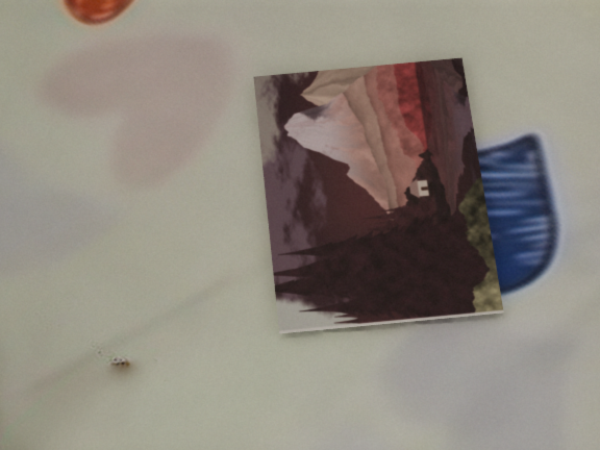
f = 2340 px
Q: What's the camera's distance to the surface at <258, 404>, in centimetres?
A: 90.7 centimeters
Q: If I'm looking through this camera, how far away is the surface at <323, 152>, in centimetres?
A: 97.0 centimeters
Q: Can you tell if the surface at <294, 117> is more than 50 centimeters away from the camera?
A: Yes
